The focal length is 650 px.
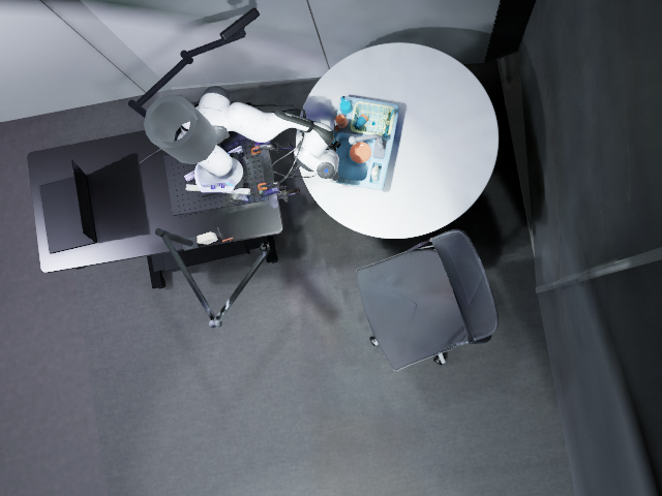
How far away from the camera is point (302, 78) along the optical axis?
4162mm

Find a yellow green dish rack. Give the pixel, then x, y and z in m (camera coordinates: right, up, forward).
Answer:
(390,129), at (0.261, 0.519, 2.848)

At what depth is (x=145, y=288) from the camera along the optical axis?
413.7 centimetres

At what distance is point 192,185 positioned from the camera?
3.009 meters

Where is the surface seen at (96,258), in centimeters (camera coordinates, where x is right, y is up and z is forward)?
(-110.6, -5.1, 306.6)

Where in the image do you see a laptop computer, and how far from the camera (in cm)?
(57,208), 310.3 cm

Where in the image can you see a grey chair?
(442, 310)

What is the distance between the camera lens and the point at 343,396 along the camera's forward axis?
3896 mm

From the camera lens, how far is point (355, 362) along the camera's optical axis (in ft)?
12.833

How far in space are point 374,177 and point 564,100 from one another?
0.930 meters

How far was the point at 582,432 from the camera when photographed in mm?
3229

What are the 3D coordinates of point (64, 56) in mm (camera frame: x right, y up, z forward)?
(-1488, 1072, 3630)

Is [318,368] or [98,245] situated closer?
[98,245]

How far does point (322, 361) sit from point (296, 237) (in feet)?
2.558

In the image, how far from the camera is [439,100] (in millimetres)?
2942

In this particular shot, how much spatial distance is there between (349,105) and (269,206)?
0.579 metres

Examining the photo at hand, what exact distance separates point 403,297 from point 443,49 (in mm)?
1586

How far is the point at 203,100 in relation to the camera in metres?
2.326

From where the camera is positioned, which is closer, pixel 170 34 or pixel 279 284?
pixel 170 34
